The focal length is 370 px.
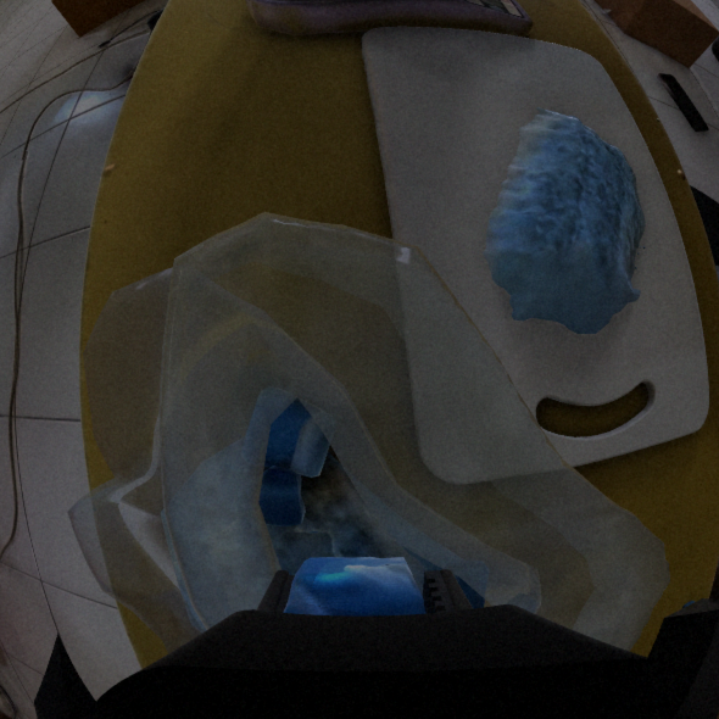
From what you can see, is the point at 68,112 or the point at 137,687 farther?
the point at 68,112

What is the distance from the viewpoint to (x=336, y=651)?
0.014 metres

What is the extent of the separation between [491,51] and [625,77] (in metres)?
0.140

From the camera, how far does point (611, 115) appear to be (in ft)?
0.584

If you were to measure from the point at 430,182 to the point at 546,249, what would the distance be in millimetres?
68

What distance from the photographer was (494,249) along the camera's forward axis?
16.7 cm

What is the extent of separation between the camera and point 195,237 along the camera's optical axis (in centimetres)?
18.2

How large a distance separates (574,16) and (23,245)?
0.874 meters

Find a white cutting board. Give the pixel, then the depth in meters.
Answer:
[447,177], 0.174 meters

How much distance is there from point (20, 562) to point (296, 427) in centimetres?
74.4

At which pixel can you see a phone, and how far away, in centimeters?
[692, 124], 44.2 centimeters

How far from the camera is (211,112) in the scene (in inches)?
7.52

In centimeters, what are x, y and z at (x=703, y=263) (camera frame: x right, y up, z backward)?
(24.6, 7.1, -17.4)

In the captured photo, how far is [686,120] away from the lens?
1.481ft

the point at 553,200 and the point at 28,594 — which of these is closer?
the point at 553,200

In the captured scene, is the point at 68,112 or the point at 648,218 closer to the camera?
the point at 648,218

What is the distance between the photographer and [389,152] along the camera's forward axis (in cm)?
17.6

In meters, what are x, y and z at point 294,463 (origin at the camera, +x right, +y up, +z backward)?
(-0.029, -0.045, -0.154)

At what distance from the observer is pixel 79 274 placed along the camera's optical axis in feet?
1.448
